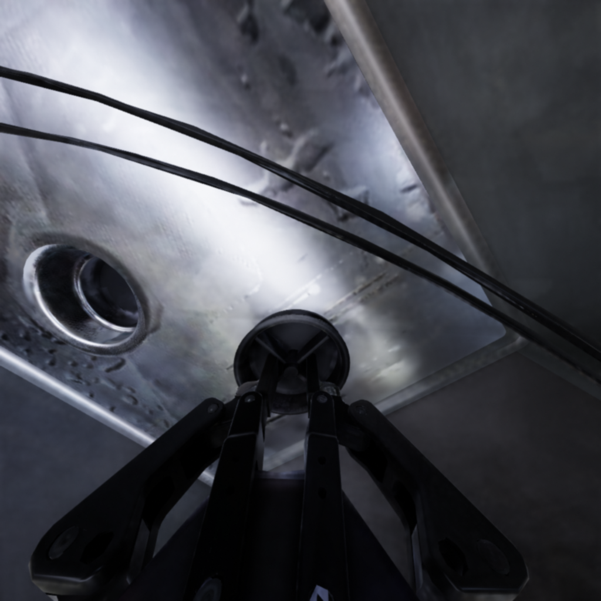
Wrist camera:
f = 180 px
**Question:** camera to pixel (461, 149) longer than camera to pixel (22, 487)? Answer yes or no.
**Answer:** no

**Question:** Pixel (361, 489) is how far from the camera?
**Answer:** 0.151m

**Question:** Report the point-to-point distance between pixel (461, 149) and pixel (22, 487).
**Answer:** 0.391m

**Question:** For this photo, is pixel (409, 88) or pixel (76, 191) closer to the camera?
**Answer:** pixel (409, 88)

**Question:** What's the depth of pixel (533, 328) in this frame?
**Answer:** 0.138m

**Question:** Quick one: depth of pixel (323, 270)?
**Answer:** 0.142m

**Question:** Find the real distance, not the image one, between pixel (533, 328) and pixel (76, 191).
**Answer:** 0.348m

